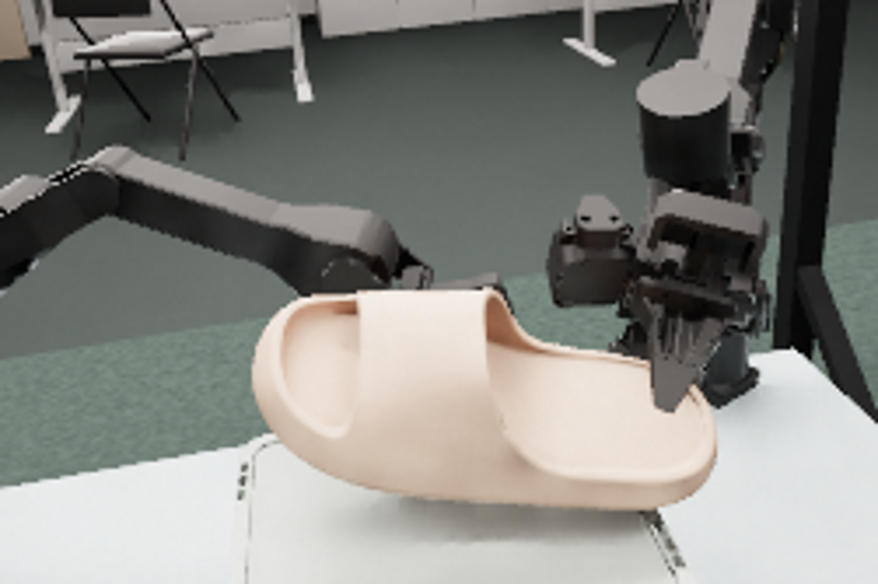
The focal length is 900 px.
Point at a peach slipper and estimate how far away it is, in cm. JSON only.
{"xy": [463, 407], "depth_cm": 45.0}
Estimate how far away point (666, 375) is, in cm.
51.6
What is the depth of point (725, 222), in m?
0.497
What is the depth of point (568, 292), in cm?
59.0
